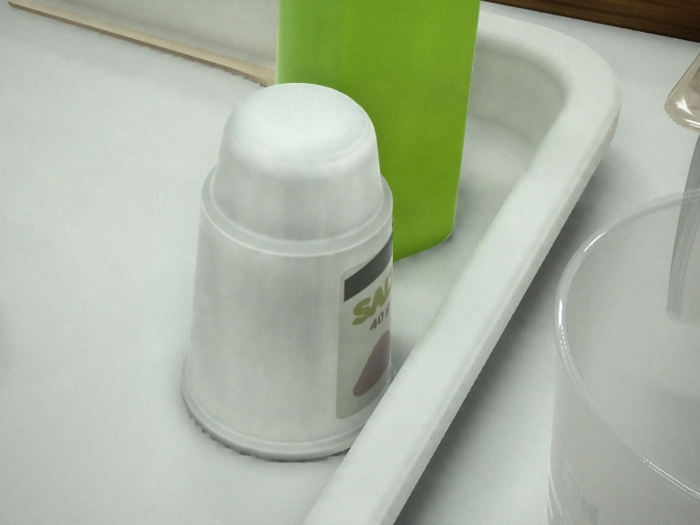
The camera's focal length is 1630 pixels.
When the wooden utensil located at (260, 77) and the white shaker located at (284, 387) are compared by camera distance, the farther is the wooden utensil.
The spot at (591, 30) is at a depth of 0.48 meters.
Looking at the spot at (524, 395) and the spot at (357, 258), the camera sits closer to the spot at (357, 258).
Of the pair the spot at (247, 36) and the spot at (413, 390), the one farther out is the spot at (247, 36).
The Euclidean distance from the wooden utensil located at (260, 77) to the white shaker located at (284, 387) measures 0.14 meters.
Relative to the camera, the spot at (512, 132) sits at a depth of 0.42 meters.
